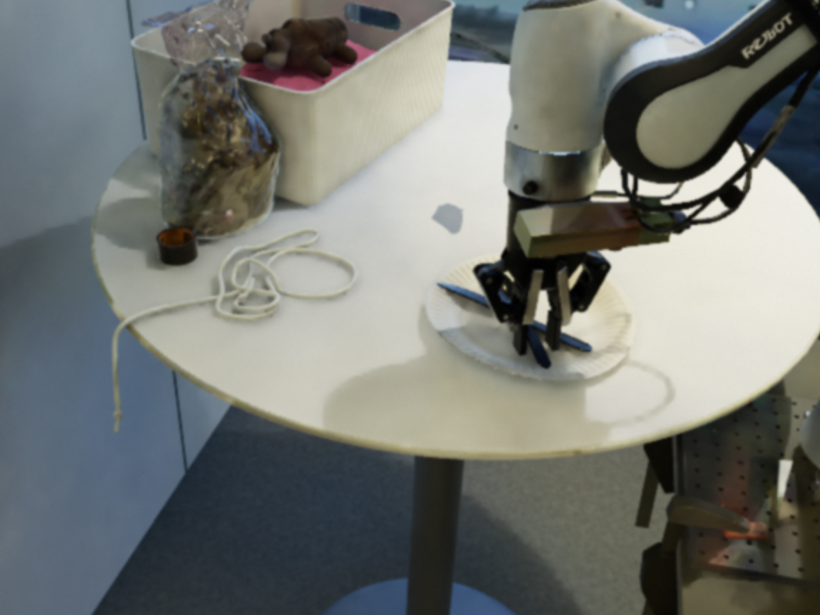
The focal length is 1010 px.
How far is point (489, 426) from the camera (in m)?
0.96
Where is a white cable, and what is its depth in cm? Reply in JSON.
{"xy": [242, 296], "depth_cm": 109.8}
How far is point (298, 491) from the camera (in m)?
2.35
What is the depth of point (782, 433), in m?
1.24
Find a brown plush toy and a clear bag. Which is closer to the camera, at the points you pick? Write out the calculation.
Brown plush toy: at (296, 39), depth: about 135.9 cm
Clear bag: at (195, 118), depth: about 114.3 cm
Compare the depths: 114.3 < 135.9
Closer: clear bag
